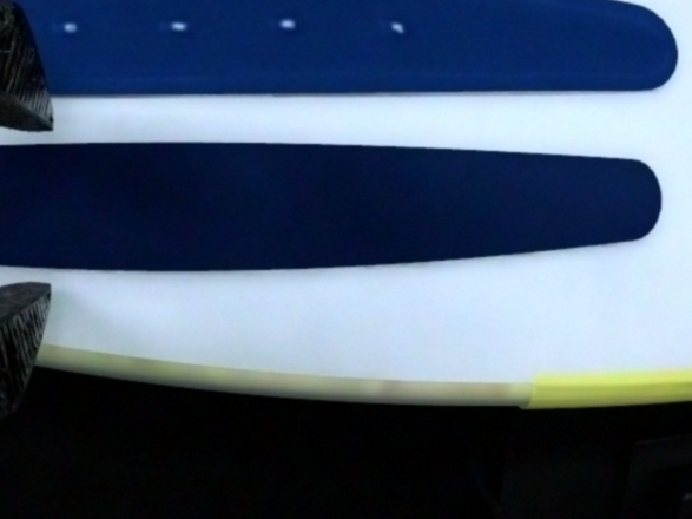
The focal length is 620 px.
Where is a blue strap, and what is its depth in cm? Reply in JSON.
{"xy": [466, 199], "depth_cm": 19.4}
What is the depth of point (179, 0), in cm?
19.9
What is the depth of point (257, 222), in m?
0.20
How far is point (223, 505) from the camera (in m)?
0.93
